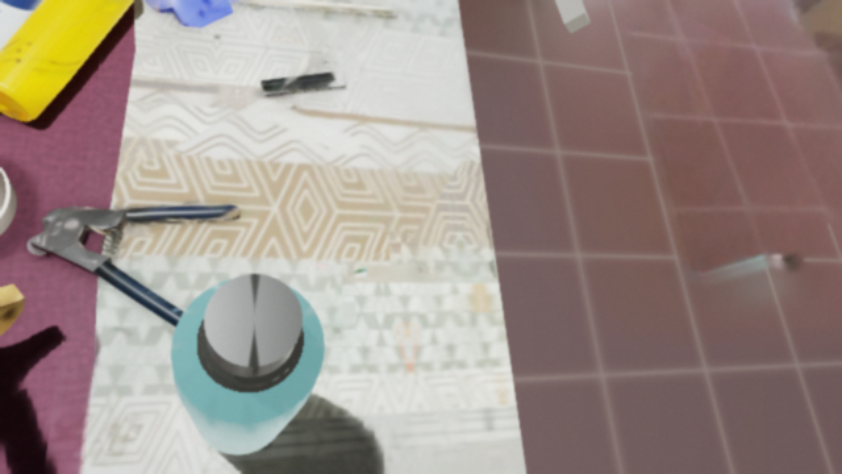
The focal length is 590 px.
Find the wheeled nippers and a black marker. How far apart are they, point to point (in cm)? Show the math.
Wheeled nippers: at (66, 223), depth ≈ 55.4 cm
Black marker: at (286, 86), depth ≈ 68.1 cm
Offset across the image ≈ 24.0 cm
Depth offset = 68.1 - 55.4 = 12.7 cm
Straight-line distance = sqrt(offset across the image^2 + depth offset^2) = sqrt(24.0^2 + 12.7^2) = 27.2 cm
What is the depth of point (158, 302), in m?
0.551
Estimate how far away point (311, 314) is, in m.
0.323
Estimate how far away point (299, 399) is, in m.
0.308
